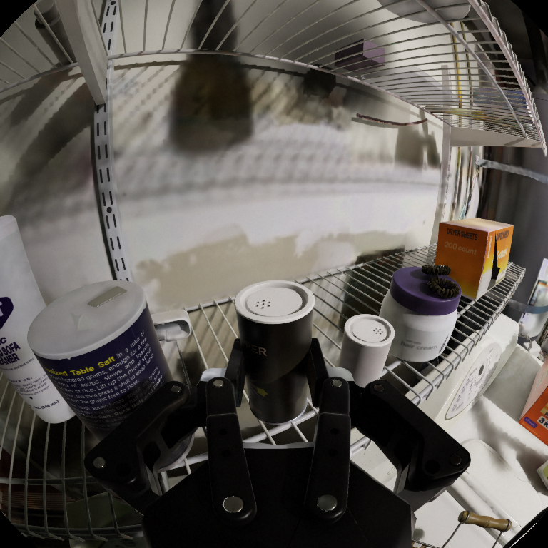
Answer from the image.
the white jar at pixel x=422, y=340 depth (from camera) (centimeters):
23.4
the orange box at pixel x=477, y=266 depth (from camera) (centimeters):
32.3
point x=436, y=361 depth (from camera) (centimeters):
117.9
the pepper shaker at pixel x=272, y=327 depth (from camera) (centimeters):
11.2
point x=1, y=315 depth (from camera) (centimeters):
10.7
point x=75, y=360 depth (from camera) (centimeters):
8.8
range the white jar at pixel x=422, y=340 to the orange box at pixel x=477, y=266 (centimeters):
21.7
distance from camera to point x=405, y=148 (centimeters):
50.8
